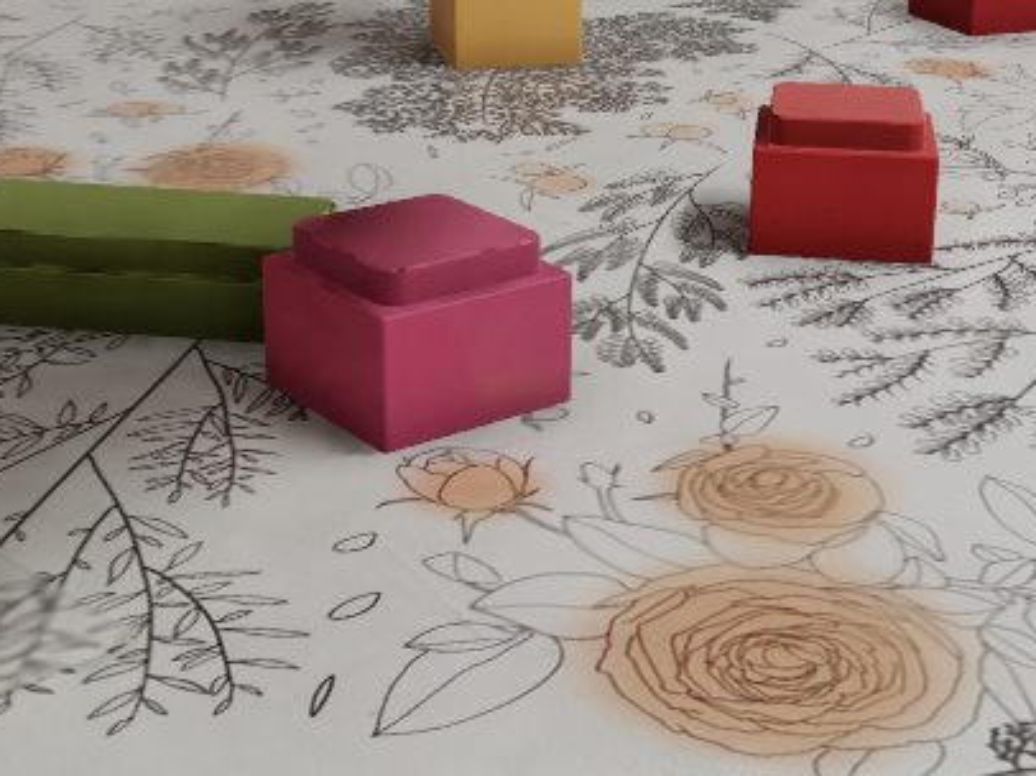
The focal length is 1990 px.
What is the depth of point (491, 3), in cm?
47.4
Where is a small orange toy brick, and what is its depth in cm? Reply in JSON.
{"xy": [486, 21], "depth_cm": 47.5}
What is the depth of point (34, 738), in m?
0.197
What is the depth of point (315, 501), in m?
0.250
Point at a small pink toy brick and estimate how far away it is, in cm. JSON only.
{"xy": [440, 325], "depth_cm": 26.4}
